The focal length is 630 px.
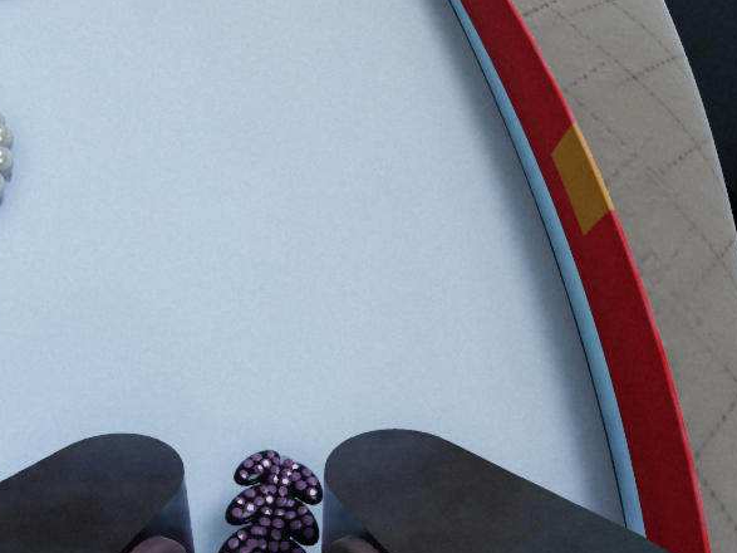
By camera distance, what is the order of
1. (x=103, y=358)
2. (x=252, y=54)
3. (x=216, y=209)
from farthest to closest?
(x=252, y=54), (x=216, y=209), (x=103, y=358)

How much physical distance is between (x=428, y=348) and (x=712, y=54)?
47.1cm

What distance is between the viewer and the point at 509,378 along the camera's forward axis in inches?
6.00

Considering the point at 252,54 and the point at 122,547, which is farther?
the point at 252,54

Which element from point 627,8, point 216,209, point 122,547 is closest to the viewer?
point 122,547

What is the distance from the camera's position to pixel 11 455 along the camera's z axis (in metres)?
0.12

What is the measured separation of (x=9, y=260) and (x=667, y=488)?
0.556 feet

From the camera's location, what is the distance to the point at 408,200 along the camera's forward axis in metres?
0.17

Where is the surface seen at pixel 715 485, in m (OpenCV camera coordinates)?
(0.101, 0.056, 0.155)

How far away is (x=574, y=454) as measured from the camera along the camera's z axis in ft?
0.48

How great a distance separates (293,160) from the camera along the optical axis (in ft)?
0.55

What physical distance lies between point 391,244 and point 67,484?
10.6cm

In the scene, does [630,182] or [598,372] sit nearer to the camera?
[598,372]

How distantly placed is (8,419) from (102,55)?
0.12 metres

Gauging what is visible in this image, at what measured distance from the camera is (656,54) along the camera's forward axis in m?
0.23

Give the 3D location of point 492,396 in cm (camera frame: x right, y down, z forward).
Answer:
(3.1, 2.9, 15.0)

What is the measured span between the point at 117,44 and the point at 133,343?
0.10 meters

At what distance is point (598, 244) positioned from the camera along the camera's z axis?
0.15 m

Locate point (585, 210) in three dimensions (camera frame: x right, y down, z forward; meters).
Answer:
(0.055, -0.017, 0.153)

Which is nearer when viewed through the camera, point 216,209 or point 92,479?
point 92,479

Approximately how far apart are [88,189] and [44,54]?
0.193 ft

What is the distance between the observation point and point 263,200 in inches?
6.35

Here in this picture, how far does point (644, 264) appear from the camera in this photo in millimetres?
181
